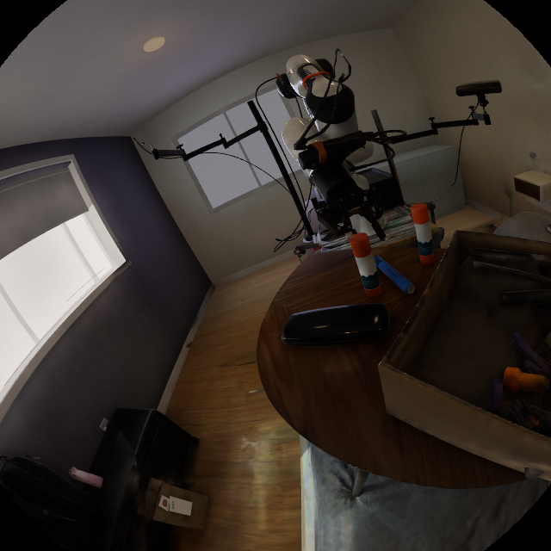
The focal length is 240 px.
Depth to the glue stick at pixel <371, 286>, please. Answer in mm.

347

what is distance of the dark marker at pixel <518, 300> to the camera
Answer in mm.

147

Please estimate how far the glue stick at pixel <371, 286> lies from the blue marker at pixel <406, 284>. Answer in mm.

56

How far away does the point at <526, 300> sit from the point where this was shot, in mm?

140

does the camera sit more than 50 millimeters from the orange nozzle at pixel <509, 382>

Yes.

